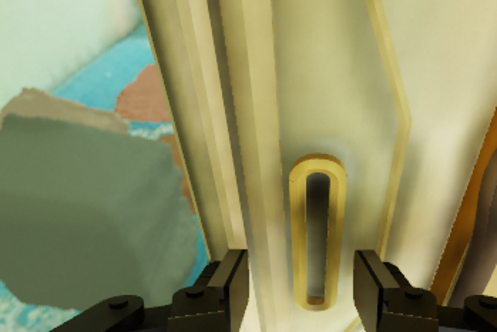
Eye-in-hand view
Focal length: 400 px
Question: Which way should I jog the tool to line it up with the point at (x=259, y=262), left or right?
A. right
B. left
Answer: B. left

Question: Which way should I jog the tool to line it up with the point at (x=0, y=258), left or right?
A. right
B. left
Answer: B. left

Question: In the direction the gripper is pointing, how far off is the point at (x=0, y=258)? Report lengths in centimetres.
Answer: 1.0 cm

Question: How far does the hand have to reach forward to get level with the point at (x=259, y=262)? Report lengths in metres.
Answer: 0.011 m

